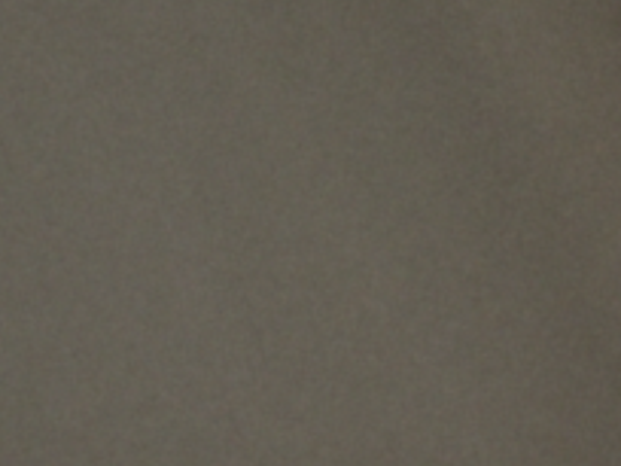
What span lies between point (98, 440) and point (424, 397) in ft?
0.265

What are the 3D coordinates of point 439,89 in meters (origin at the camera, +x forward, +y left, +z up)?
(0.678, -0.019, 0.021)

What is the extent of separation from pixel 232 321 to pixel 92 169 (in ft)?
0.133

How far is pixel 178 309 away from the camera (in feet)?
2.057

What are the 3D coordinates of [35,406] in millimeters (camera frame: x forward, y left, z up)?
(602, 36, -23)

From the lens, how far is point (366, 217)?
664mm

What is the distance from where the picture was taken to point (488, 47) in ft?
2.256

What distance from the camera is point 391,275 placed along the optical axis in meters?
0.671

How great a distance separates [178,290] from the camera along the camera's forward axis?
2.056 feet

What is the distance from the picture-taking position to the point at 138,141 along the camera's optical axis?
2.021ft

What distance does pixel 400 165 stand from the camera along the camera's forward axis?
670 mm

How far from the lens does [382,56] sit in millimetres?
664

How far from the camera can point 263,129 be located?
64.0cm

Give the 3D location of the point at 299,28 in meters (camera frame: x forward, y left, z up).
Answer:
(0.646, 0.001, 0.028)
